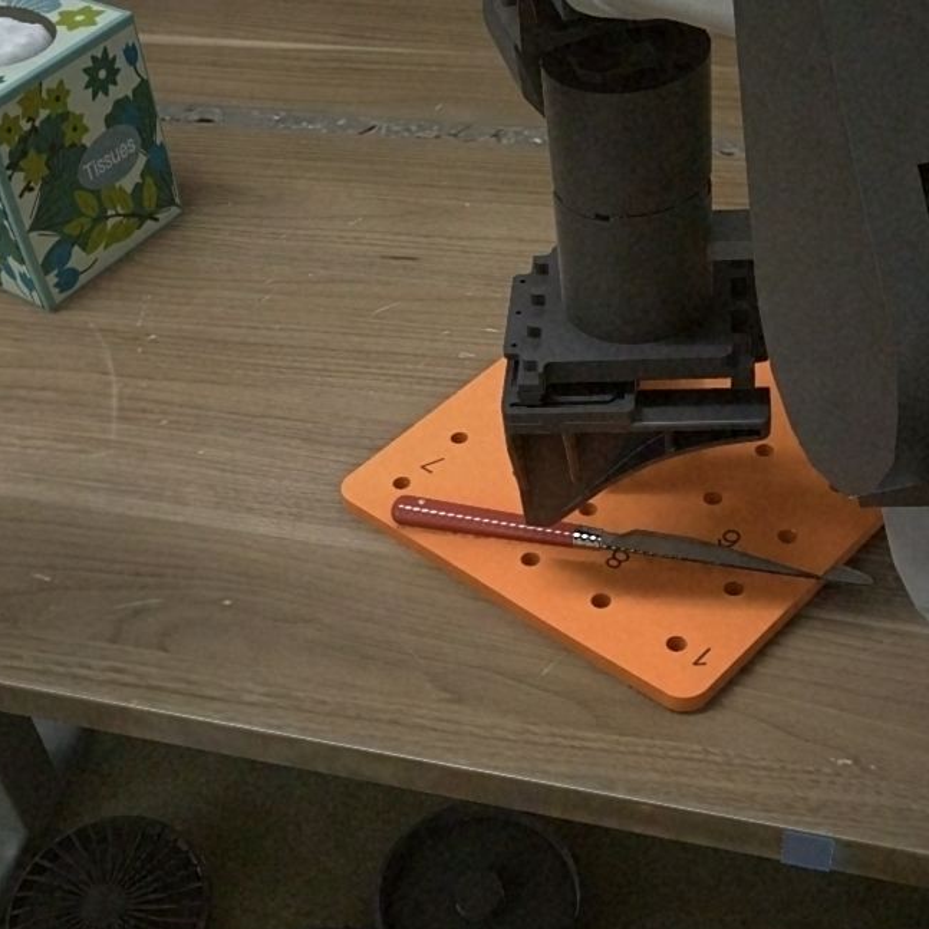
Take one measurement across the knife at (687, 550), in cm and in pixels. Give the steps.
True size ~ 20.9 cm
Opposite edges: (390, 508), (868, 576)
Size in the image = sqrt((868 - 390)**2 + (576 - 508)**2) = 483 px
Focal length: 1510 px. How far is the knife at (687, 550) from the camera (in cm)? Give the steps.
Distance from the camera = focal length * true size / size in the image = 1510 * 20.9 / 483 = 65.3 cm
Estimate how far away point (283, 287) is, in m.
0.838
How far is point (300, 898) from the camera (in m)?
1.555
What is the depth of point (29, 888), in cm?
153.9
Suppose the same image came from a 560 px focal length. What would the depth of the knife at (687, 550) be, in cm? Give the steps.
Distance from the camera = focal length * true size / size in the image = 560 * 20.9 / 483 = 24.2 cm
